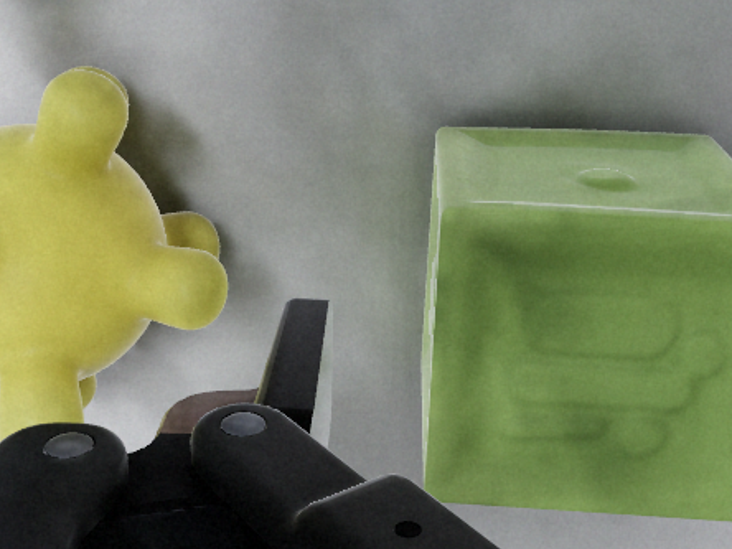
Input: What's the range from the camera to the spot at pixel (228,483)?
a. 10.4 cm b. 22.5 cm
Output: a
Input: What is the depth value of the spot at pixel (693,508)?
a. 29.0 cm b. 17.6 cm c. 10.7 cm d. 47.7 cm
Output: b
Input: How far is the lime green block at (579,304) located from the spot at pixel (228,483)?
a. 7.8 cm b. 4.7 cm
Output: a
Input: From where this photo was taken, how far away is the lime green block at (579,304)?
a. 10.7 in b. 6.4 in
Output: b
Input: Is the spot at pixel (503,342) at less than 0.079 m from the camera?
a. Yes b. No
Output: b
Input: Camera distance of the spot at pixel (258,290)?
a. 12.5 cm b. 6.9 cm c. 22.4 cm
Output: c
